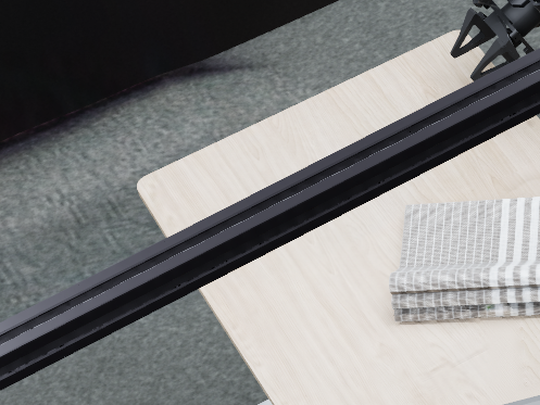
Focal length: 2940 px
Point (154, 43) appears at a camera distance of 578 centimetres.
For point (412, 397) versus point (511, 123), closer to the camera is point (511, 123).
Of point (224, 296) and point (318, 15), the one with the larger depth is point (318, 15).
